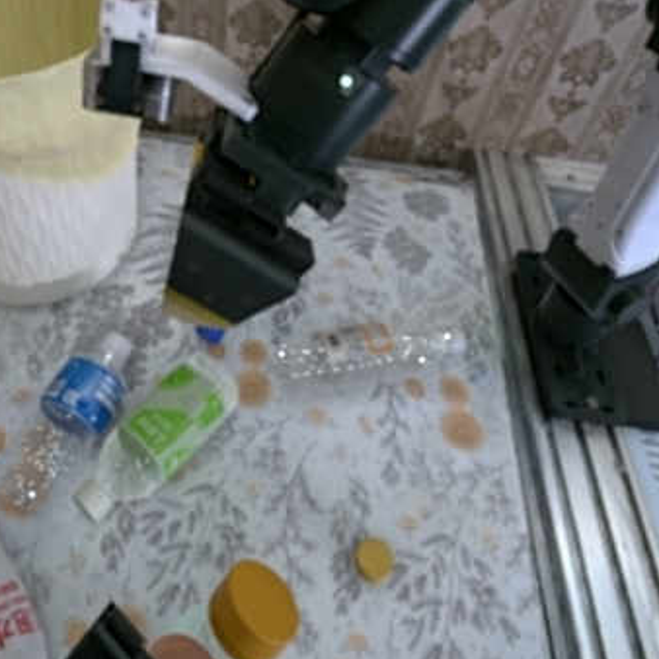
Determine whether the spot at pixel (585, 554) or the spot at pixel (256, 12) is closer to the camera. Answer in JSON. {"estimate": "spot at pixel (585, 554)"}
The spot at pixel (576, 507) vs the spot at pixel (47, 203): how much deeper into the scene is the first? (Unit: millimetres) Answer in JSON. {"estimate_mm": 116}
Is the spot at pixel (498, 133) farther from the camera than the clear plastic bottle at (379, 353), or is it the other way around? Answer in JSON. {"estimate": "spot at pixel (498, 133)"}
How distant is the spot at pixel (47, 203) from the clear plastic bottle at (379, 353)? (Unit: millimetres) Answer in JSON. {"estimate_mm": 337}
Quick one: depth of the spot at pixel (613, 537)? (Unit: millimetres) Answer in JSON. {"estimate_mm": 632}
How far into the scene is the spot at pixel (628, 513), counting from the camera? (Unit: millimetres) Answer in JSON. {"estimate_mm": 646}
